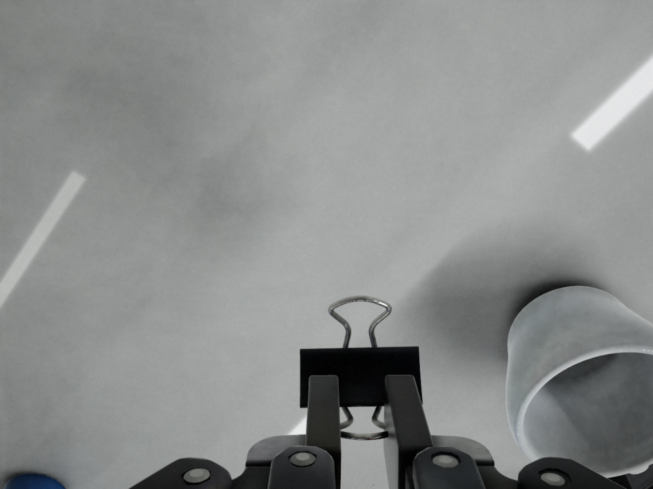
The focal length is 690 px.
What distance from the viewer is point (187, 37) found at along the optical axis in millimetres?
210

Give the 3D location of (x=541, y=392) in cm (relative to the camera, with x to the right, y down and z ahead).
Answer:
(8.3, 5.7, 26.7)

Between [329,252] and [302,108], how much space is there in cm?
5.6

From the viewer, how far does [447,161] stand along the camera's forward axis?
233 millimetres

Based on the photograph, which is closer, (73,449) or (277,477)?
(277,477)

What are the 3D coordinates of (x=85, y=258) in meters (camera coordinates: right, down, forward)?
(-0.088, 0.005, 0.251)

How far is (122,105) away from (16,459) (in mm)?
180

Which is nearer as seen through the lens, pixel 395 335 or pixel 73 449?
pixel 395 335

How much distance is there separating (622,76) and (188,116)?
0.455 ft

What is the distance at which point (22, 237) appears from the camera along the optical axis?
246 millimetres

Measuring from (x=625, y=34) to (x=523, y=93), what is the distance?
0.112ft

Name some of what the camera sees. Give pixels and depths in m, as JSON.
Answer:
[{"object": "black binder clip", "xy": [350, 365], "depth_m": 0.186}]

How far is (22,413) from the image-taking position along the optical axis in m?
0.292

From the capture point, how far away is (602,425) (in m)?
0.258

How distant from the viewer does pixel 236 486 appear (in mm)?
128

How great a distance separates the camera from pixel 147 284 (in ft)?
0.845

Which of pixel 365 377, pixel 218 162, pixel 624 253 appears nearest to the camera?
pixel 365 377

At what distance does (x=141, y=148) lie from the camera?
22.9 centimetres
